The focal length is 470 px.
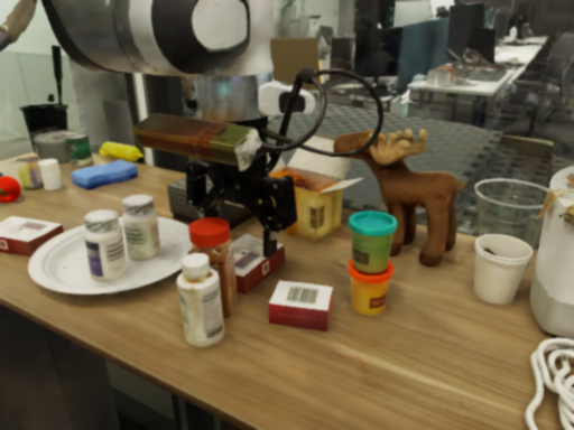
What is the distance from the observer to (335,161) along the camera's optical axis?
0.727m

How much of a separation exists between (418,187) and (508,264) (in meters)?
0.146

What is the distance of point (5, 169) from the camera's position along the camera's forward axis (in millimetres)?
1016

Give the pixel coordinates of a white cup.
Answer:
[496, 282]

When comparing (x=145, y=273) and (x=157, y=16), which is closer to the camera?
(x=157, y=16)

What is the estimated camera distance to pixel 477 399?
1.375ft

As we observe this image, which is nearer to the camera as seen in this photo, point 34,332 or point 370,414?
point 370,414

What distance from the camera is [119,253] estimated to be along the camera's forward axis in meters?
0.590

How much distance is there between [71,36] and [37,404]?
103.5cm

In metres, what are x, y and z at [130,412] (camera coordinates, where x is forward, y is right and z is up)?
(1.659, -0.555, -0.702)

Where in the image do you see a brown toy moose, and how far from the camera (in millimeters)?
(442, 197), 591 millimeters

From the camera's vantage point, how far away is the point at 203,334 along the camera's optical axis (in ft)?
1.564

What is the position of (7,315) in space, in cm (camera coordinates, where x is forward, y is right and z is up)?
(103.3, -61.8, -22.2)

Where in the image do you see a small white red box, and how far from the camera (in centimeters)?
[314,298], 51.4 centimeters

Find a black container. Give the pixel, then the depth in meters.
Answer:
[53, 117], 1.098 meters

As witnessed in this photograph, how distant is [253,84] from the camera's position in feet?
1.580

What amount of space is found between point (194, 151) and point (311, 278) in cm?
24.2

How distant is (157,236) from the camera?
645 millimetres

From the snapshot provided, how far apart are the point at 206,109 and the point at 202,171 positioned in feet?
0.340

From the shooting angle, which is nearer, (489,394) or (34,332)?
(489,394)

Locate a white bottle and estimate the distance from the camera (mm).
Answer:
(146,244), 632 mm

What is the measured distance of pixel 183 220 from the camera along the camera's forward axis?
0.759m
